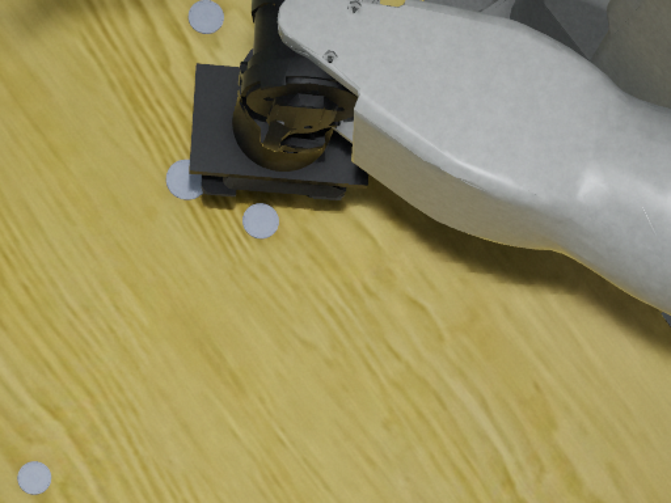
Q1. How far from the camera would you say the round grey disc located at (258,222) is? Report lengths in m.
A1. 1.56

Q2. How far off is point (417,439) from whoever took this picture? Report lengths in m.
A2. 1.53

Q3. Is the separation between point (412,169) and the camera under 0.58 metres? Return a boolean.
A3. false

Q4. How far is point (556,324) from where the picture was taken? Report lengths in m.
A4. 1.57

Q5. Quick one: how much further out is point (502,273) than point (312,129)? Report lengths in m.
A5. 0.21

